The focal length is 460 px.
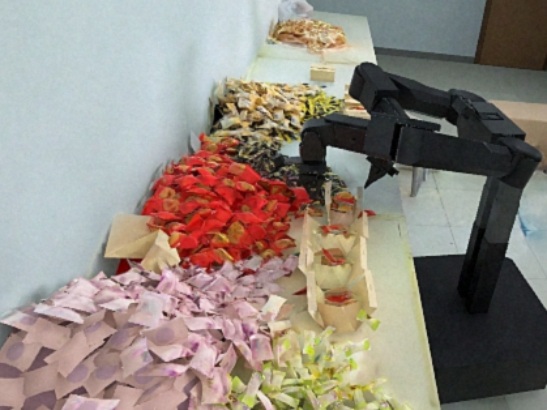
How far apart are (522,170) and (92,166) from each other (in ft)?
3.293

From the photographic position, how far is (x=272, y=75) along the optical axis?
2.529 m

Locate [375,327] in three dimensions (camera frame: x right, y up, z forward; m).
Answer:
(0.223, -0.257, 0.937)

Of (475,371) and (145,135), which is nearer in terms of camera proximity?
(145,135)

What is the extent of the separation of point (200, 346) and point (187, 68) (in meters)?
1.043

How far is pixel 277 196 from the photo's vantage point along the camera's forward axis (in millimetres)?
1385

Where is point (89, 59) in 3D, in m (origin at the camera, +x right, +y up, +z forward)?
(-0.326, 0.282, 1.018)

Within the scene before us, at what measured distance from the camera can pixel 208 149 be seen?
1.696m

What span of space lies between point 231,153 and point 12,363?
1.054 meters

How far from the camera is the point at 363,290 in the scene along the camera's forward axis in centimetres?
104.6

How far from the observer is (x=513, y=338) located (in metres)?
1.531

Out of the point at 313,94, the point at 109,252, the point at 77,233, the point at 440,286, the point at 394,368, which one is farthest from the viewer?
the point at 313,94

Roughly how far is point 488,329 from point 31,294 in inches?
55.65

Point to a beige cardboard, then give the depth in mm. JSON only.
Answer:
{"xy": [127, 244], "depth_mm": 1127}

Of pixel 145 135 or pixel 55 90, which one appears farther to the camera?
pixel 145 135

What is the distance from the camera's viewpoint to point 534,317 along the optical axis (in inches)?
63.13

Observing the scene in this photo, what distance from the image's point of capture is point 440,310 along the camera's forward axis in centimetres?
168.5

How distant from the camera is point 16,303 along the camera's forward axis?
85.0cm
